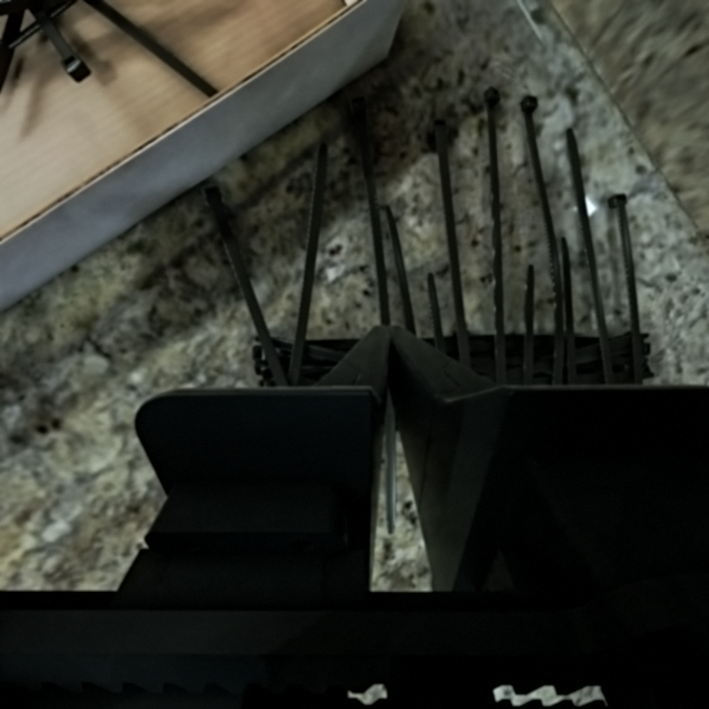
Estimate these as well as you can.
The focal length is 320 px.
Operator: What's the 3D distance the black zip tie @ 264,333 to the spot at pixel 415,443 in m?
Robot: approx. 0.083 m
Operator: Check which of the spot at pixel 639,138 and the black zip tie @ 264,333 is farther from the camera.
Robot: the spot at pixel 639,138
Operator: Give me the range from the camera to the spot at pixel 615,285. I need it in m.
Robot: approx. 0.179 m
